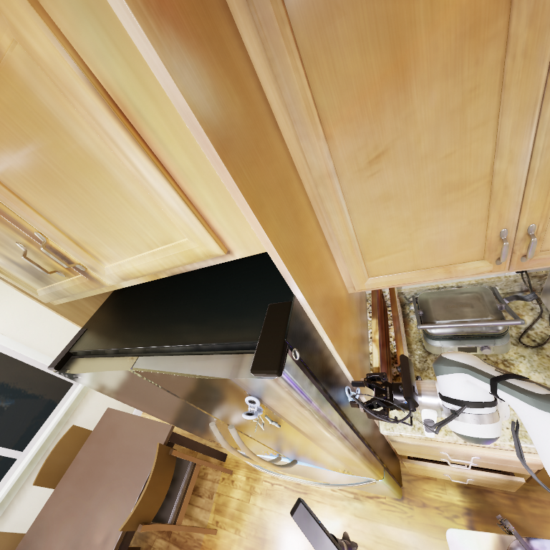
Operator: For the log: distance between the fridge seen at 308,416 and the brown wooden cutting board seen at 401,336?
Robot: 516 millimeters
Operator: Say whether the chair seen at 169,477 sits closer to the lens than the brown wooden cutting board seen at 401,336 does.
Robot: no
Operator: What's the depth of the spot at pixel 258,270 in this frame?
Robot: 647 millimeters
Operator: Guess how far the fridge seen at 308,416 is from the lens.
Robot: 549 millimeters
